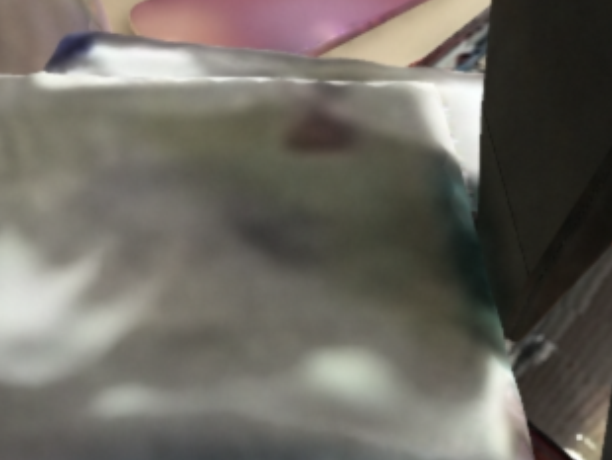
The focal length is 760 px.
Question: How far away from the viewer does the silver battery pack at column 241, row 202 sit? Tell me briefly.
Answer: Somewhere near 94 mm.

Question: So how far away from us is the surface at column 524, row 457 in this picture? Answer in a sentence.
Answer: I'd estimate 80 mm.

Question: How far away from the viewer does the surface at column 261, row 425 sit? Answer in a sentence.
Answer: Its depth is about 78 mm.

